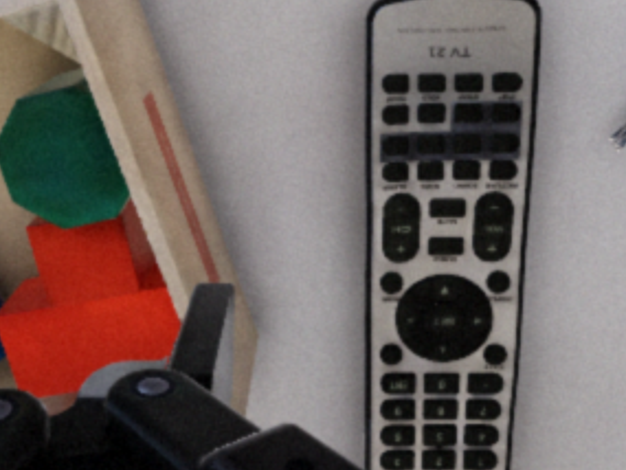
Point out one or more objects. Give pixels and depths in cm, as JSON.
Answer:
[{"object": "black silver remote", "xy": [442, 77], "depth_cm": 24.5}]

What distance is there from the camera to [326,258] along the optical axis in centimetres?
29.1

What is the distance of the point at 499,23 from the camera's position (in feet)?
0.788

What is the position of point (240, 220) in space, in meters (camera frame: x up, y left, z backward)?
(0.005, 0.024, -0.287)

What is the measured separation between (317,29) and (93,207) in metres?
0.086

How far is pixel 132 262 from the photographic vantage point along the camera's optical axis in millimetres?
257

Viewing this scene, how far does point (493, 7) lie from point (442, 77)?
23 millimetres

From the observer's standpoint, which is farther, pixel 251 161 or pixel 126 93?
pixel 251 161

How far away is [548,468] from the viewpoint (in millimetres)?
319

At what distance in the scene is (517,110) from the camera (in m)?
0.247

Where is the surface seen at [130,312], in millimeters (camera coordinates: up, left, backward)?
(-23, 55, -262)

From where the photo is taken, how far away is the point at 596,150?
0.276 m

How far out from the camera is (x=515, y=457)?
317mm

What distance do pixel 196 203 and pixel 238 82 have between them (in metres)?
0.040

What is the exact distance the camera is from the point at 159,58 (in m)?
0.266

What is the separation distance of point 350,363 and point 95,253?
3.92 inches
